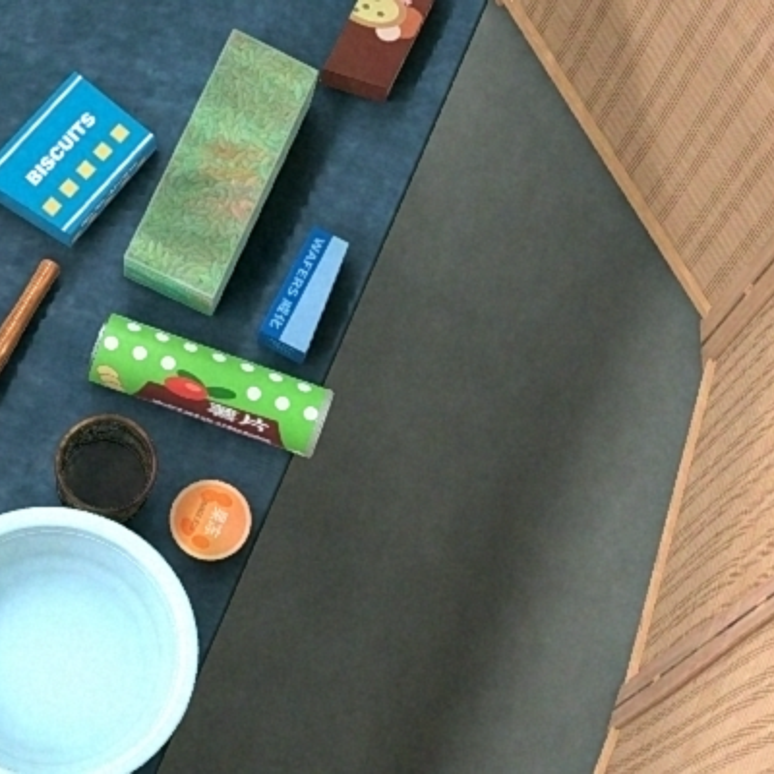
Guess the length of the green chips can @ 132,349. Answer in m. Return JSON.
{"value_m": 0.22}
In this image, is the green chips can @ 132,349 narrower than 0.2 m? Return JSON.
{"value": true}
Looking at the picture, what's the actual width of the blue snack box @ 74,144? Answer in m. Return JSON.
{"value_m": 0.14}
